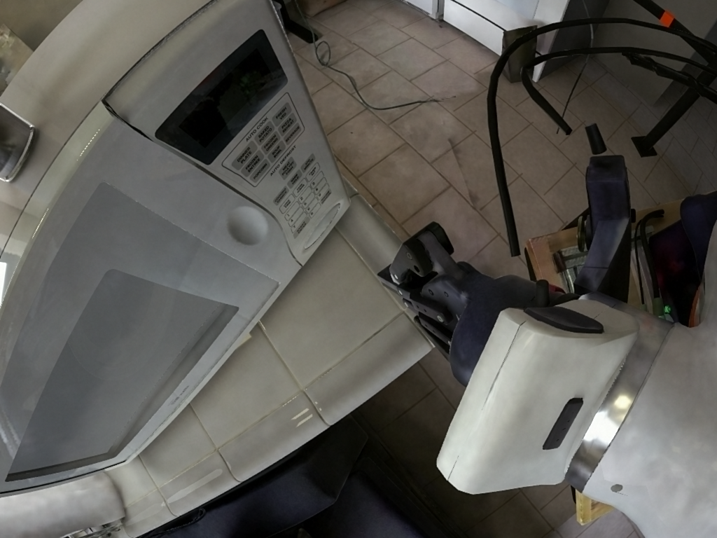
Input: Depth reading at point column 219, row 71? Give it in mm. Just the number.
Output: 140
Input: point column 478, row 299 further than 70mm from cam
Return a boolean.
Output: true
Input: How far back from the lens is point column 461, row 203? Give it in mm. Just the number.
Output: 1365
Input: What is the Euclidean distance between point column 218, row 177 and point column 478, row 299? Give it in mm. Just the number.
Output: 171
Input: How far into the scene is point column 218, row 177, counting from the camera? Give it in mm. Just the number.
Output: 190
